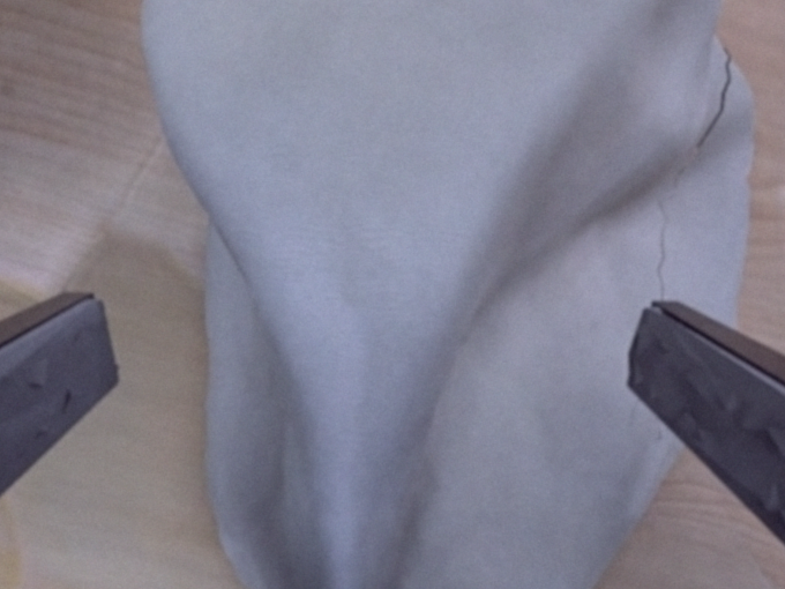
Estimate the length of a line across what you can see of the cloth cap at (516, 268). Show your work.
Physical size ≈ 18.6 cm
Endpoints: (205, 315), (747, 234)
Size in pixels = √((747 − 205)² + (315 − 234)²) = 548 px
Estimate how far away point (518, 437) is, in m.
0.128
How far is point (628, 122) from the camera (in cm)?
8.7
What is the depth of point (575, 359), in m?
0.131
